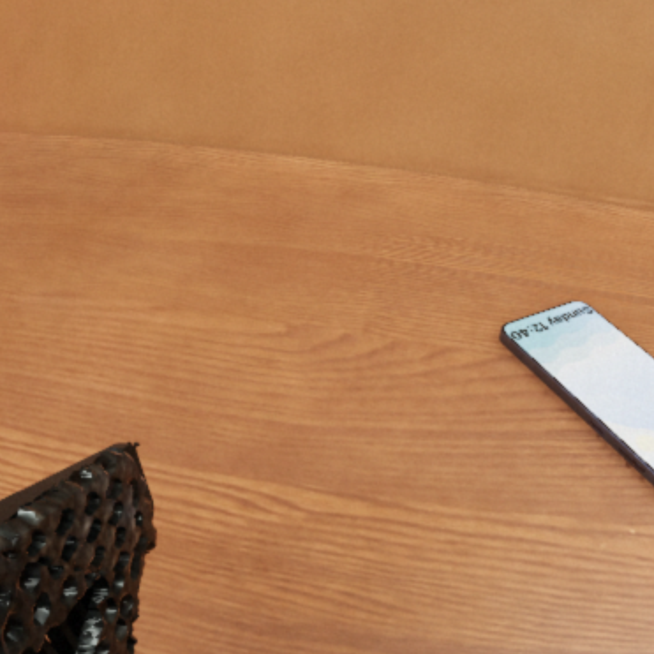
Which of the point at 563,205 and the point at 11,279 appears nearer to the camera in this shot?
the point at 11,279

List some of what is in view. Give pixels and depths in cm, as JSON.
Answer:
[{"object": "phone", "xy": [607, 378], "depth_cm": 37.7}]

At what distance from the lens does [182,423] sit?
1.166 feet

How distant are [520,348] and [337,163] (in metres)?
0.285

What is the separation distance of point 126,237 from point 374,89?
246 millimetres

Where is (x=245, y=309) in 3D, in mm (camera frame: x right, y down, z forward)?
(-51, -11, 434)

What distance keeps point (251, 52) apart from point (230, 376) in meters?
0.333

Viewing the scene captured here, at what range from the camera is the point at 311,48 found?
56.9cm

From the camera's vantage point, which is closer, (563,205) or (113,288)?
(113,288)

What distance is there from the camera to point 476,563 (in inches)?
11.44

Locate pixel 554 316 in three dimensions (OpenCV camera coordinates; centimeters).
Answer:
(14.5, -0.7, 42.4)

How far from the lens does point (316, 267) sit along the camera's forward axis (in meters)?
0.474

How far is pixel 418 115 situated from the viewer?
1.895 feet

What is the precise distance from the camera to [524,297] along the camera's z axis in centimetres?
45.4

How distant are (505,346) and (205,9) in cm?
40.0

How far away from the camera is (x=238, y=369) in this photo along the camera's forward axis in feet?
1.280

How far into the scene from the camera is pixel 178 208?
53.4cm
